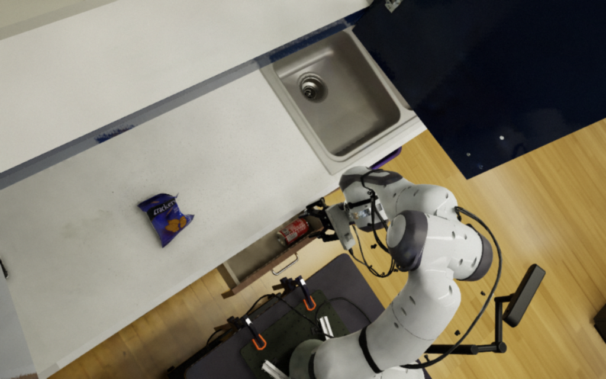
what is distance of the red can near (297, 229) to the camera
A: 3.22 metres B: 1.69 metres
B
From this vantage point, how far off is the point at (467, 93)?
A: 1.00 metres B: 0.53 metres
A
How distant is the blue snack bag near (163, 214) from the red can near (297, 229)?
A: 0.49 metres B: 5.09 metres C: 2.33 metres D: 1.06 metres
A
What's the z-distance of the blue snack bag near (163, 214) from the camera?
A: 2.98 metres B: 1.38 metres C: 0.64 metres D: 6.42 metres
B
How far is the point at (492, 128) located from the point at (1, 292)?
A: 0.54 metres B: 0.89 metres
B
Which one's nearer, the point at (492, 128) or the point at (51, 280)?
A: the point at (51, 280) B: the point at (492, 128)
B
